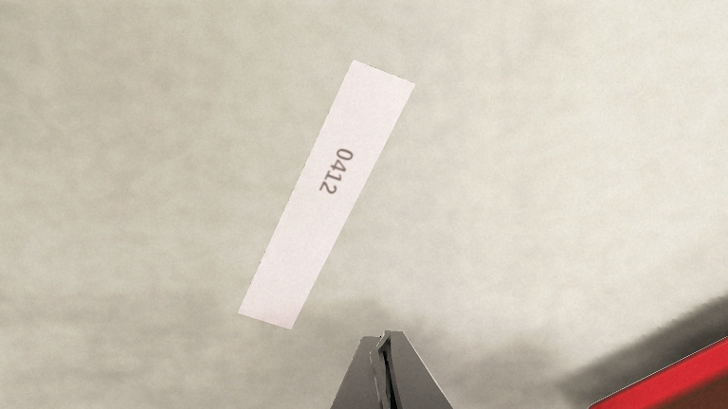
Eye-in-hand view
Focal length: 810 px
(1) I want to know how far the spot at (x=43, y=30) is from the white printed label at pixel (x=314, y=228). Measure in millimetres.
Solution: 60mm
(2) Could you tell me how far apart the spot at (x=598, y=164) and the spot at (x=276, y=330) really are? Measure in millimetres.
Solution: 75mm
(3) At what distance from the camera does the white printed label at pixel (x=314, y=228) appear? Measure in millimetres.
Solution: 158mm
